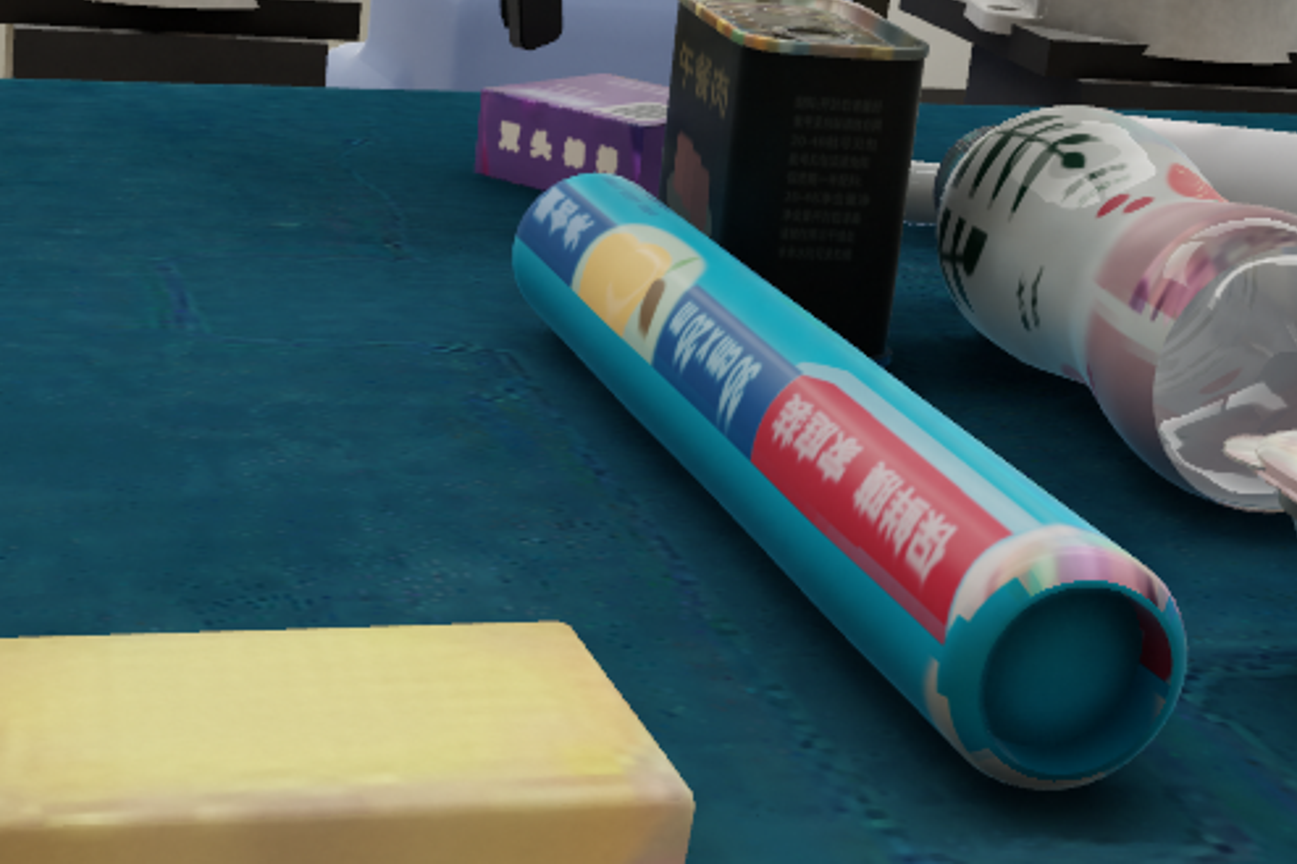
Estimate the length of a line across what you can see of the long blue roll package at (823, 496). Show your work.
Physical size ≈ 4.5 cm
Opposite edges: (774, 561), (907, 386)
Apparent size = √((907 - 774)² + (561 - 386)²) = 220 px
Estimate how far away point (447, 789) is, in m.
0.371
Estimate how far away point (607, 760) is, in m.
0.384
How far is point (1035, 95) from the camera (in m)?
1.288
